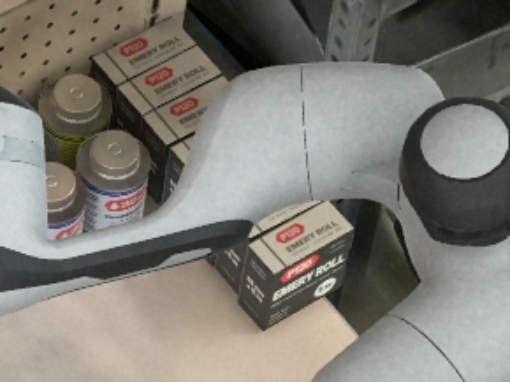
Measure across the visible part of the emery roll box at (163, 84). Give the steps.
Physical span ≈ 10.4 cm
Edges: (110, 125), (203, 54)
Span in pixels = √((203 − 110)² + (125 − 54)²) = 117 px
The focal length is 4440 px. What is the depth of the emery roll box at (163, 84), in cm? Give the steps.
Distance = focal length × physical span ÷ span in pixels = 4440 × 10.4 ÷ 117 = 394.7 cm
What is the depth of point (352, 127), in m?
3.478
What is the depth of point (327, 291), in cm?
391.3
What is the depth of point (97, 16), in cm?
391.4
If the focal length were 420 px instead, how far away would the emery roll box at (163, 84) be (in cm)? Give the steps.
Distance = focal length × physical span ÷ span in pixels = 420 × 10.4 ÷ 117 = 37.3 cm
